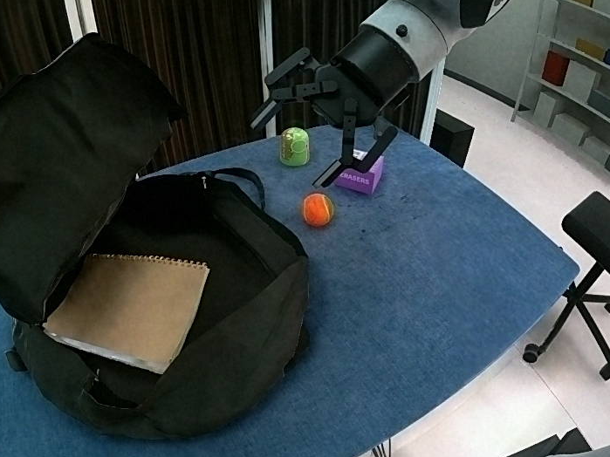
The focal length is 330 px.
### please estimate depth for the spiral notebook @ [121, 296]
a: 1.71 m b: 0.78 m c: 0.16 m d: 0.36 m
d

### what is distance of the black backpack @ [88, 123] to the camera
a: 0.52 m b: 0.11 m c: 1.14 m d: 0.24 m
d

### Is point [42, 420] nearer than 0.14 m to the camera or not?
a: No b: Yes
a

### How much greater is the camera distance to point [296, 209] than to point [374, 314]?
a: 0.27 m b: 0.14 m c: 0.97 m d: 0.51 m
b

